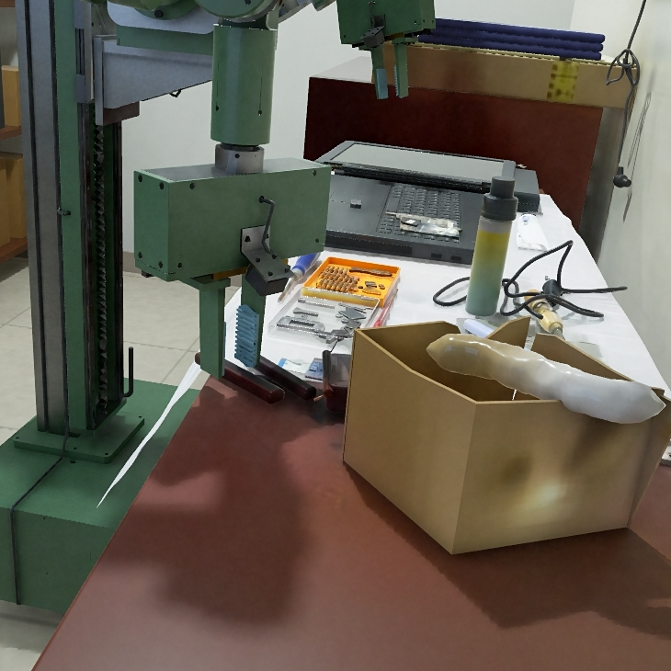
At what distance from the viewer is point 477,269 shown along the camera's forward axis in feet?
2.81

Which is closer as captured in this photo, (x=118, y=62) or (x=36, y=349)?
(x=118, y=62)

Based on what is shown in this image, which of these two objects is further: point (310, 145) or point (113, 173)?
point (310, 145)

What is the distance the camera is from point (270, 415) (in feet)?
2.07

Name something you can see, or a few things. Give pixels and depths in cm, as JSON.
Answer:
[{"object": "long dark bar", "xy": [252, 385], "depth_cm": 65.2}, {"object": "yellow green bottle", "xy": [480, 300], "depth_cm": 86.5}, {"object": "black plastic screen bezel", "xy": [341, 147], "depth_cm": 153.7}, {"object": "electronic component", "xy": [420, 225], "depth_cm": 109.9}, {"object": "folded mat", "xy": [593, 43], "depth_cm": 155.0}, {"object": "open brown cardboard box", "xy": [598, 426], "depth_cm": 48.8}]

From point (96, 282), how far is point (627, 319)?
942mm

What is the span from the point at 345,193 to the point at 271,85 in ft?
2.15

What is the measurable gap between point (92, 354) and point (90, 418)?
0.12 metres

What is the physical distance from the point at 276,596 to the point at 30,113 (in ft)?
3.59

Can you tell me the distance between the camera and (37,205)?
1374 mm

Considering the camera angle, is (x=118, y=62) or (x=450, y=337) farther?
(x=118, y=62)

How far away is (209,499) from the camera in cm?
52.0

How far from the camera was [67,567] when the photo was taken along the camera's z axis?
1.34m

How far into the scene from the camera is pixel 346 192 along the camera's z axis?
1.25m

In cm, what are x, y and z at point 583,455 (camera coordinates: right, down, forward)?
(14.8, 7.1, 49.3)

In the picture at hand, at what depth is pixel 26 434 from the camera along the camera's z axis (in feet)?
4.96

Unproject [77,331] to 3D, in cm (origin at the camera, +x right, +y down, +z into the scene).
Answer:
(-43.7, -0.7, 139.8)

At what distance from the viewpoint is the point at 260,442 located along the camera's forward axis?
59.2cm
